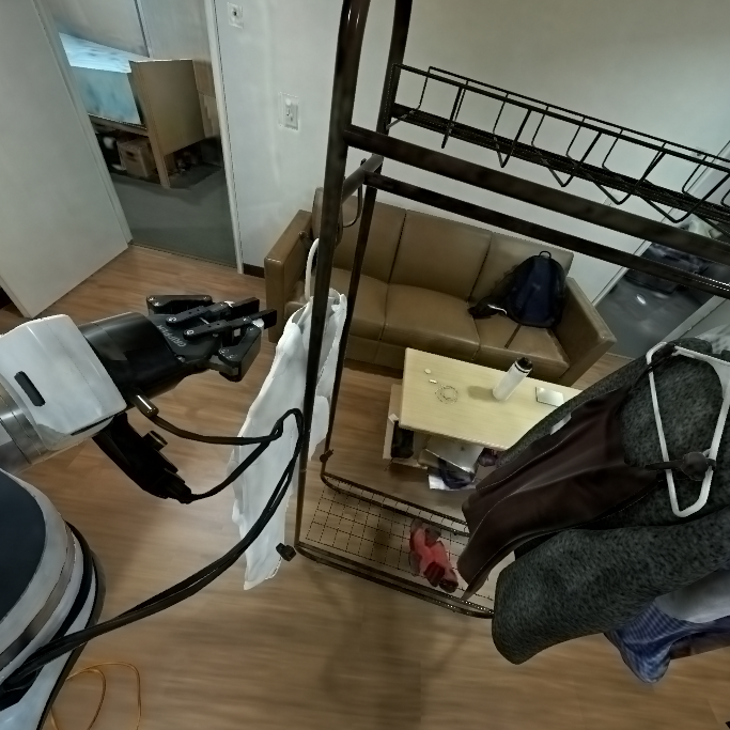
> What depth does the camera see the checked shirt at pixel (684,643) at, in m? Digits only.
0.540
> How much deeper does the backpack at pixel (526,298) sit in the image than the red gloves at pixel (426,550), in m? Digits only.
0.669
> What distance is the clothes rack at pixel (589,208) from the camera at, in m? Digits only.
0.256
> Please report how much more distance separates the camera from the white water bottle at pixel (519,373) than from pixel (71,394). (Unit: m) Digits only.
1.193
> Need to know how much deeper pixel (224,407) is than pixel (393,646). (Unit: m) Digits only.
0.552
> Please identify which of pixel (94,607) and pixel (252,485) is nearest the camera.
pixel (94,607)
